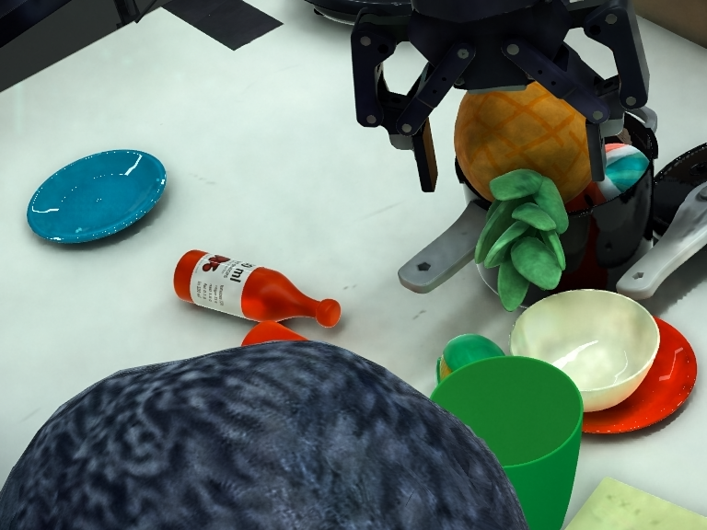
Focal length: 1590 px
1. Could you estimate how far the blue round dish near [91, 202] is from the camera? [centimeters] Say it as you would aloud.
one hundred nine centimetres
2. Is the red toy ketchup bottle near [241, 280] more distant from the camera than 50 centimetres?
yes
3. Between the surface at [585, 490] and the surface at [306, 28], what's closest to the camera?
the surface at [585, 490]
